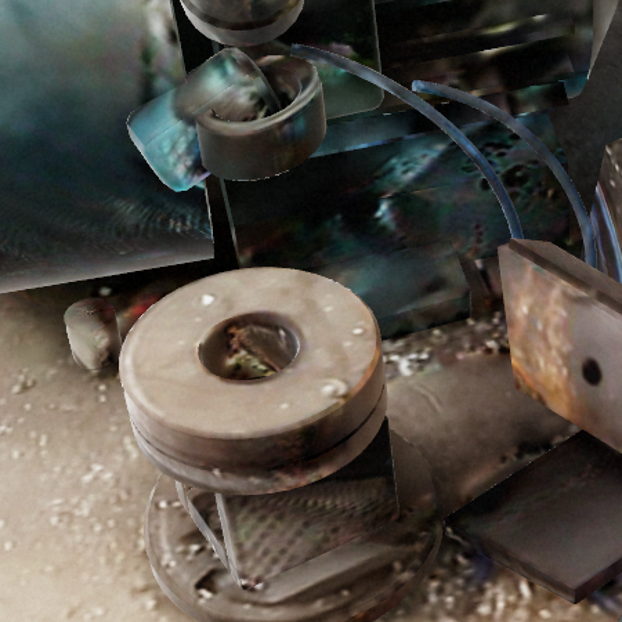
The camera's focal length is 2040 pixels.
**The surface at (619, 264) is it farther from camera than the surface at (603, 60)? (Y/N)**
N

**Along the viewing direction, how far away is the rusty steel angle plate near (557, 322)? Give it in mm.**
Close to 738 mm.

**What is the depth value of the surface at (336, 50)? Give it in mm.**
About 756 mm from the camera.

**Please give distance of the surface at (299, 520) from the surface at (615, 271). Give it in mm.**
That's roughly 185 mm.

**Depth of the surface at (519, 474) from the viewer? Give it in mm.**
About 762 mm.

